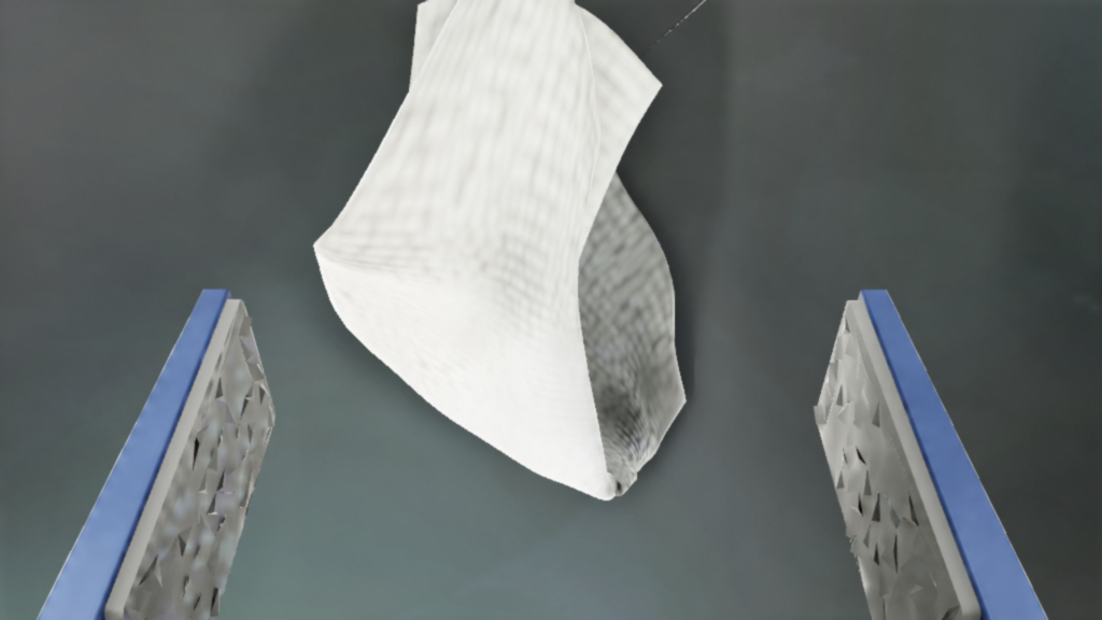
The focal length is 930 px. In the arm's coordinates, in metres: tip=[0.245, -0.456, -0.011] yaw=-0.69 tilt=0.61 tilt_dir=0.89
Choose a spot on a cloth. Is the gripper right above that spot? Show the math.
Cloth: pixel (495, 306)
Going straight down, the gripper lands at: (548, 312)
Gap right in the picture ≈ -0.011 m
Gap up in the picture ≈ 0.001 m
Picture right, in the arm's axes = (cos(yaw), sin(yaw)) = (cos(-0.69), sin(-0.69)) = (0.771, -0.637)
Picture up, in the arm's axes = (-sin(yaw), cos(yaw)) = (0.637, 0.771)
Move = gap right × picture right + gap up × picture up = -0.011 × (0.771, -0.637) + 0.001 × (0.637, 0.771) = (-0.008, 0.008) m
Target = tip + move = (0.245, -0.456) + (-0.008, 0.008) = (0.237, -0.448) m
Distance to move = √((-0.008)² + 0.008²) = 0.011 m
Lined up (within 0.02 m)? 0.011 < 0.02, so yes
